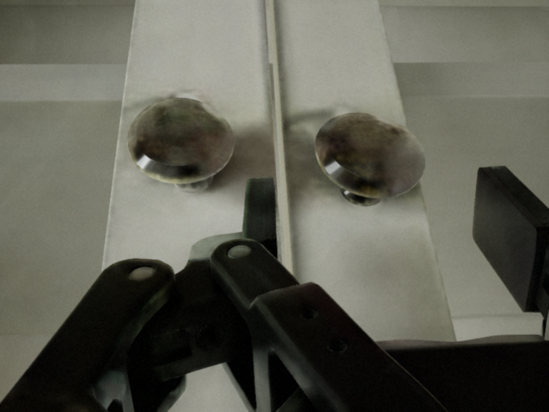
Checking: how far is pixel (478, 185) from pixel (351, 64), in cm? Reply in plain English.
Approximately 10.7 cm.
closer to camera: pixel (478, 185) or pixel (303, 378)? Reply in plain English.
Going with pixel (303, 378).
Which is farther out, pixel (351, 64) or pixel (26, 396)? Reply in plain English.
Farther: pixel (351, 64)
